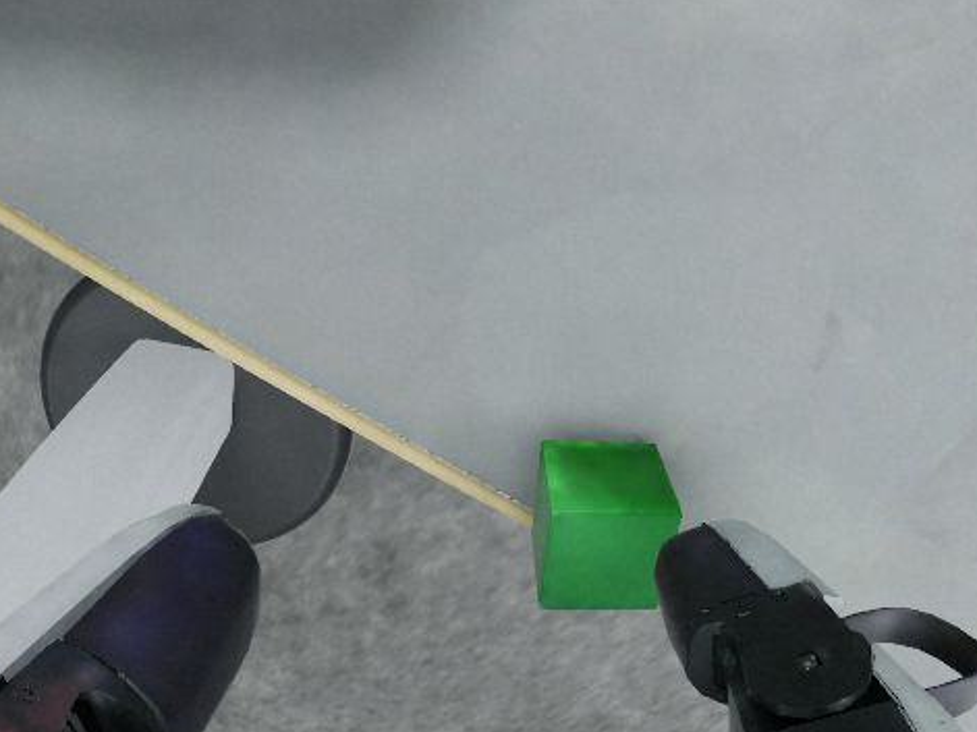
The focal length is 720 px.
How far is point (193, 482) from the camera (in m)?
0.735
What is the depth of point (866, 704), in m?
0.070
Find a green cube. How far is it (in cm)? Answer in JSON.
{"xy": [617, 496], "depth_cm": 20.8}
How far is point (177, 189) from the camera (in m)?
0.191
